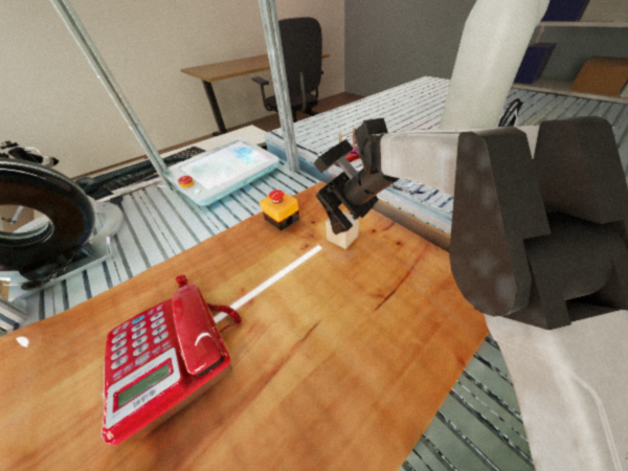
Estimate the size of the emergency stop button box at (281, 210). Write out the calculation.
Actual size ≈ 9.7 cm
Edge pixels: (268, 195), (292, 222)
Size in the image = √((292 - 268)² + (222 - 195)²) = 36 px
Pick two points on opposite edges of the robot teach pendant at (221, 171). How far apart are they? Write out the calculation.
Actual size ≈ 32.7 cm
Edge pixels: (178, 190), (268, 152)
Size in the image = √((268 - 178)² + (190 - 152)²) = 98 px
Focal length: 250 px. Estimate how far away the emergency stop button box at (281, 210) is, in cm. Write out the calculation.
Depth = focal length × actual size / size in the image = 250 × 9.7 / 36 = 67.4 cm
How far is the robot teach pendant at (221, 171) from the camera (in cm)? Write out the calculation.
Depth = focal length × actual size / size in the image = 250 × 32.7 / 98 = 83.4 cm
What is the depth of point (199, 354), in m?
0.35
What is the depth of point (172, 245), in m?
0.64
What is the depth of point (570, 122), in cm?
15.7
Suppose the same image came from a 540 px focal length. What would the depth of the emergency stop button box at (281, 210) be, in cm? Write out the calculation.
Depth = focal length × actual size / size in the image = 540 × 9.7 / 36 = 145.5 cm
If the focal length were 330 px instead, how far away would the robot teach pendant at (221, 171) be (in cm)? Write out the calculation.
Depth = focal length × actual size / size in the image = 330 × 32.7 / 98 = 110.1 cm
